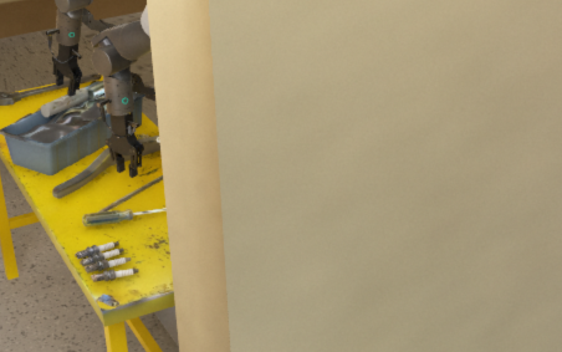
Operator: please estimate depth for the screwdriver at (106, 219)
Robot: Roughly 6.3 ft.
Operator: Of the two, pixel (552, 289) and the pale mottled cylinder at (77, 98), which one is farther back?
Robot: The pale mottled cylinder at (77, 98).
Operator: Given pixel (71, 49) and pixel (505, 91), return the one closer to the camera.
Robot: Pixel (505, 91).
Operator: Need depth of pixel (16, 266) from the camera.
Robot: Roughly 9.1 ft.
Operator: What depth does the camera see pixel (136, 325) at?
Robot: Roughly 7.4 ft.
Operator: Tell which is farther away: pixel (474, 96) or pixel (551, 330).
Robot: Pixel (551, 330).
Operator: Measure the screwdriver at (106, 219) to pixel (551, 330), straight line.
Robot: Roughly 3.0 ft.
